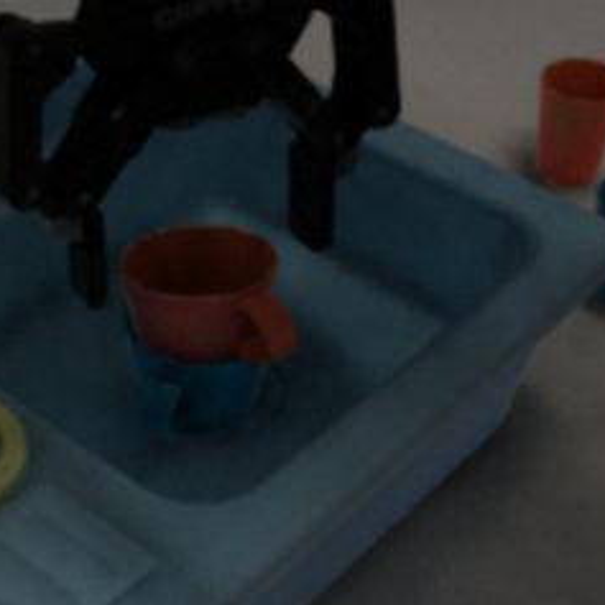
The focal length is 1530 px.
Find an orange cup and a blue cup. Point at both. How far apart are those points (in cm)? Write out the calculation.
Orange cup: pixel (172, 302), depth ≈ 53.9 cm
Blue cup: pixel (213, 399), depth ≈ 56.6 cm
Offset across the image ≈ 3.8 cm
Depth offset = 56.6 − 53.9 = 2.7 cm
Distance = √(offset across the image² + depth offset²) = √(3.8² + 2.7²) = 4.7 cm
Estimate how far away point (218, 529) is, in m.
0.47
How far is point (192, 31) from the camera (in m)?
0.50
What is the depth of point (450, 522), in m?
0.60
